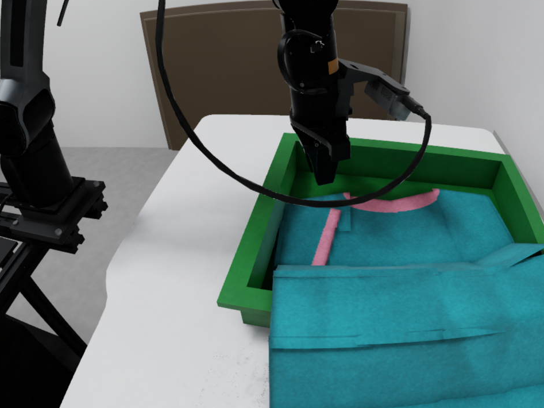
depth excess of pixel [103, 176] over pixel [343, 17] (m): 0.496
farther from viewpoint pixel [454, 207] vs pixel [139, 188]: pixel [139, 188]
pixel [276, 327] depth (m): 0.282
